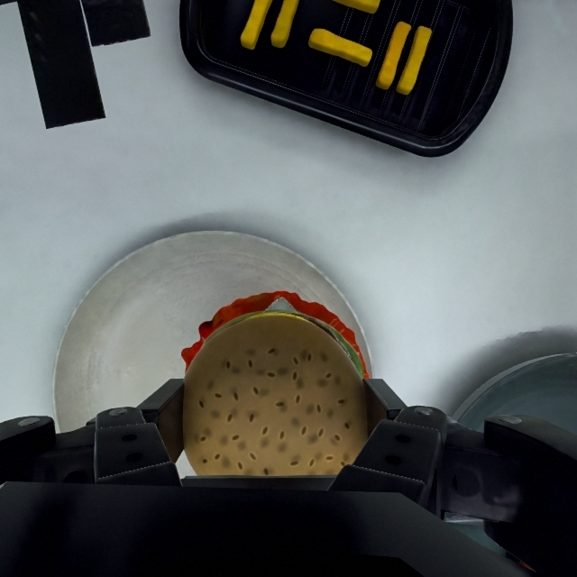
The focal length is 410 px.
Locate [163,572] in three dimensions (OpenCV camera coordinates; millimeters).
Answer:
(-7, 16, 23)

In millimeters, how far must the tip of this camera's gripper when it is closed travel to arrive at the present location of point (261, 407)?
28

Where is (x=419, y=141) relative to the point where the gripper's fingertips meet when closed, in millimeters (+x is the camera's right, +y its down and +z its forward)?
(106, -156, 171)

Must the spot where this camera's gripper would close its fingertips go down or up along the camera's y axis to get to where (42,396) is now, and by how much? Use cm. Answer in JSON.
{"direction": "down", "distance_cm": 5.0}

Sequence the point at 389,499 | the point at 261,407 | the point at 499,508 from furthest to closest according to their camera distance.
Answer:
the point at 261,407
the point at 499,508
the point at 389,499

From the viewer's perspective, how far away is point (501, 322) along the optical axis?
362 mm

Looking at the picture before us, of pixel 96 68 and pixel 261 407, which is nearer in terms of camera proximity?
pixel 261 407

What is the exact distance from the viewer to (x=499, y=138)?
1.165ft

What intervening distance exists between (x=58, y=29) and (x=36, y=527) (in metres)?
0.433

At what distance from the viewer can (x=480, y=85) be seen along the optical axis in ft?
1.061

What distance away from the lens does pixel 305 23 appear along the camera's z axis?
13.55 inches

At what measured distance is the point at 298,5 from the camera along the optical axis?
344mm

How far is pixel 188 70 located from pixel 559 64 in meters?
0.315

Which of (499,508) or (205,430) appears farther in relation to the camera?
(205,430)

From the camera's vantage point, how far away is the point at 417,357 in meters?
0.361

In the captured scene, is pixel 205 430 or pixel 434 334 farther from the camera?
pixel 434 334

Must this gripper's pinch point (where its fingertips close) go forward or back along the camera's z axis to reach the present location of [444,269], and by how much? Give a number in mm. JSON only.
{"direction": "forward", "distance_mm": 208}

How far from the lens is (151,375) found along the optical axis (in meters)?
0.350

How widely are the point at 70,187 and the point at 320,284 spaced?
0.224m

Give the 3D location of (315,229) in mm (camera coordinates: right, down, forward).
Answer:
(23, -51, 354)

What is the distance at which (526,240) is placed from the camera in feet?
1.179

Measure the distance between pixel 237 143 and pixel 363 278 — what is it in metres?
0.157

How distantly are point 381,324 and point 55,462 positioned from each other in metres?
0.299

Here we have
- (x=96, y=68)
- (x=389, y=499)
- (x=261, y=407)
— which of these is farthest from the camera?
(x=96, y=68)

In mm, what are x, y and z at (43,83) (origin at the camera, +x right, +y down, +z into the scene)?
(-203, -170, 343)

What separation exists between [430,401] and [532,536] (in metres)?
0.295

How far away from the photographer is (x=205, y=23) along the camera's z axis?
32.4cm
